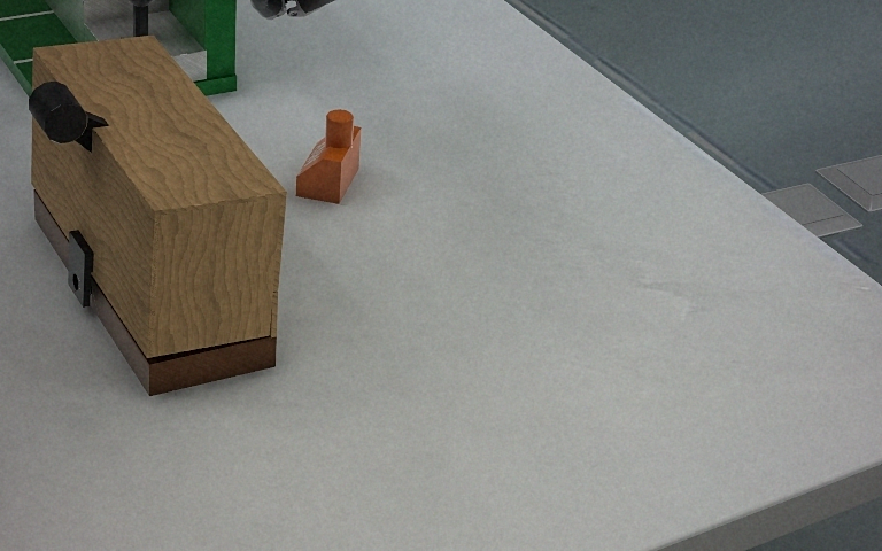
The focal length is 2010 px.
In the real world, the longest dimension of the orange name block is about 5 centimeters.
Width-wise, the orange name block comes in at 3 centimeters.
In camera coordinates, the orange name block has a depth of 105 centimeters.
